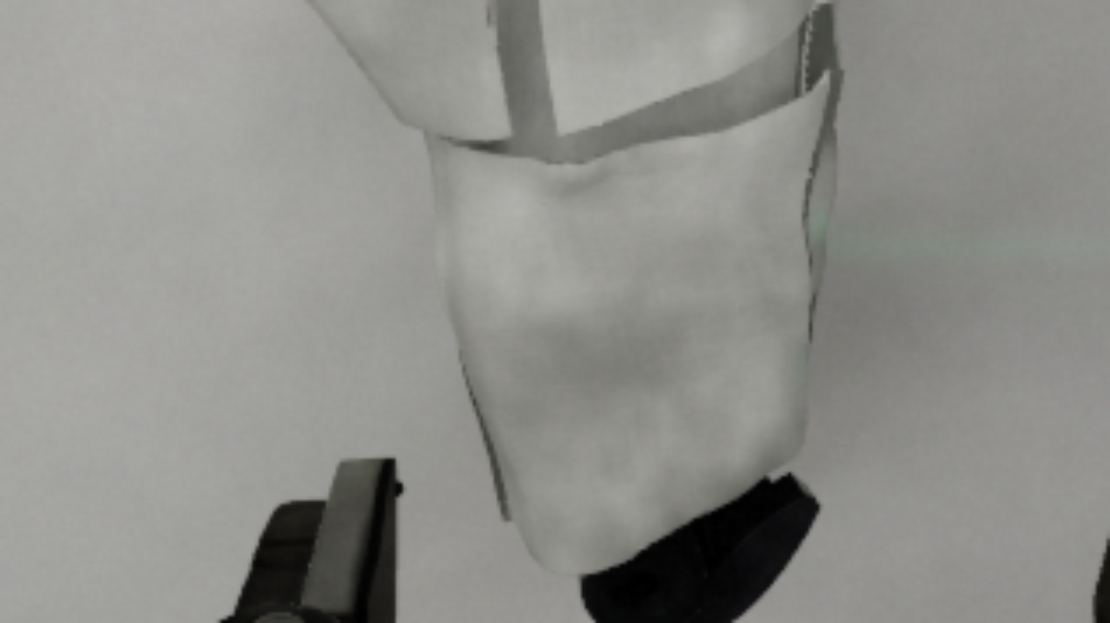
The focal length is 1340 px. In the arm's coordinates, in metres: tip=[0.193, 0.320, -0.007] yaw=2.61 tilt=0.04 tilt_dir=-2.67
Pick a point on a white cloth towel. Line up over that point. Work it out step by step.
White cloth towel: pixel (618, 383)
Going straight down, the gripper lands at: (664, 344)
Offset right in the picture ≈ -0.008 m
Offset up in the picture ≈ -0.006 m
Picture right, in the arm's axes = (cos(yaw), sin(yaw)) = (cos(2.61), sin(2.61)) = (-0.862, 0.507)
Picture up, in the arm's axes = (-sin(yaw), cos(yaw)) = (-0.507, -0.862)
Move = offset right × picture right + offset up × picture up = -0.008 × (-0.862, 0.507) + (-0.006) × (-0.507, -0.862) = (0.010, 0.001) m
New position = tip + move = (0.193, 0.320) + (0.010, 0.001) = (0.203, 0.321) m
Distance to move = √(0.010² + 0.001²) = 0.010 m
Already lined up (within 0.02 m)? 0.010 < 0.02, so yes
